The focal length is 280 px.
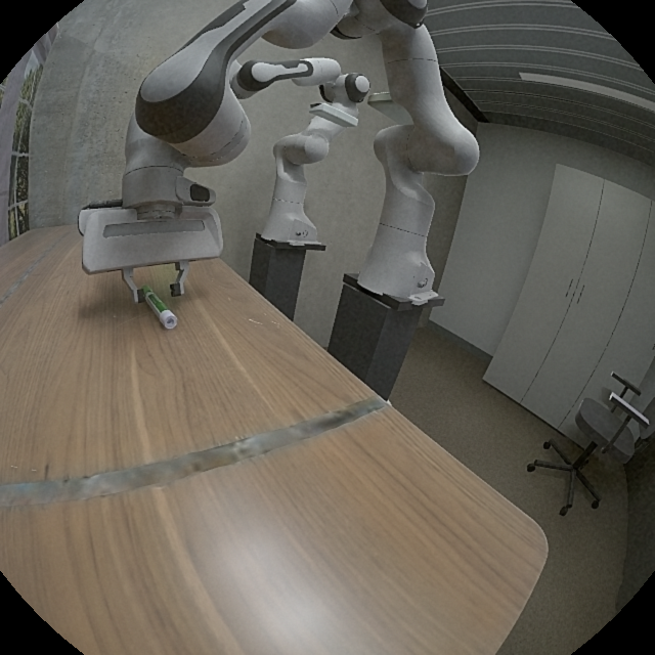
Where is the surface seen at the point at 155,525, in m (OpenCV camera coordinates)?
(-0.098, 0.113, 0.111)

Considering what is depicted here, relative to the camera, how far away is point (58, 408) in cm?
14.8

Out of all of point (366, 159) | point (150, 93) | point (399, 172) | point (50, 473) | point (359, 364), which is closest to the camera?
point (50, 473)

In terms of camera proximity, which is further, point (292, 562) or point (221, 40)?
point (221, 40)

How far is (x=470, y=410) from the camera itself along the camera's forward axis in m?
1.726

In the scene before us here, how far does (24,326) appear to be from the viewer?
0.682 ft

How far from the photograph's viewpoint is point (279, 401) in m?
0.240

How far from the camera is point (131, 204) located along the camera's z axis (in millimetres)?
256

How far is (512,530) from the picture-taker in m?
0.141

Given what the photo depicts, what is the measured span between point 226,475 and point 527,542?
23.0 centimetres

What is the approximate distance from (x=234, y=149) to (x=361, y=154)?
1586 millimetres

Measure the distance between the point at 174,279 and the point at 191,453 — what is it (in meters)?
0.375

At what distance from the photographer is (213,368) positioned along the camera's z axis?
0.259 meters

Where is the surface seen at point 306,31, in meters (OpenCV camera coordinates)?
(-0.028, -0.393, 0.222)

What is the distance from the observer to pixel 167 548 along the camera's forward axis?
0.333ft

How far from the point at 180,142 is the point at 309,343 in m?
0.281

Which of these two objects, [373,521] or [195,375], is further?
[195,375]
